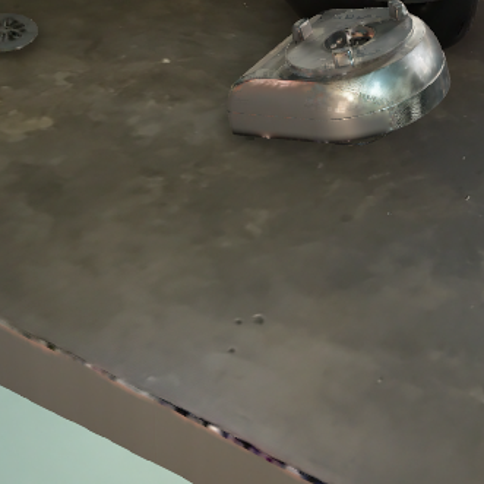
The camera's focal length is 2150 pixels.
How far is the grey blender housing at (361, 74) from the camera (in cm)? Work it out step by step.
Real size ≈ 18.6 cm
Edges: (228, 94), (446, 62)
Size in the image = √((446 − 228)² + (94 − 62)²) = 220 px
Depth = focal length × real size ÷ size in the image = 2150 × 18.6 ÷ 220 = 181.8 cm
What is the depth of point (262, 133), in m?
1.815
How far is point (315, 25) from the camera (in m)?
1.841
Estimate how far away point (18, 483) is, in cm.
200.8
